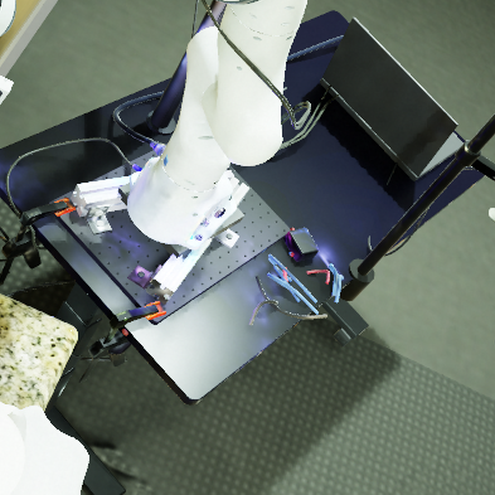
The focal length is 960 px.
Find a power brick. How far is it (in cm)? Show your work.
Position in the image: (300, 237)
Opposite edges: (294, 230), (308, 259)
Size in pixels = √((308 - 294)² + (259 - 230)²) = 32 px
Actual size ≈ 6.6 cm
Depth = focal length × actual size / size in pixels = 960 × 6.6 / 32 = 198.0 cm
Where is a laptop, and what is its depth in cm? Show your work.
Position in the image: (396, 130)
Opposite edges: (336, 48), (443, 161)
Size in pixels = √((443 - 336)² + (161 - 48)²) = 156 px
Actual size ≈ 39.0 cm
Depth = focal length × actual size / size in pixels = 960 × 39.0 / 156 = 240.0 cm
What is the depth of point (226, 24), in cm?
141.6
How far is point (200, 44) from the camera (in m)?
1.557
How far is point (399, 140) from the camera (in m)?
2.270
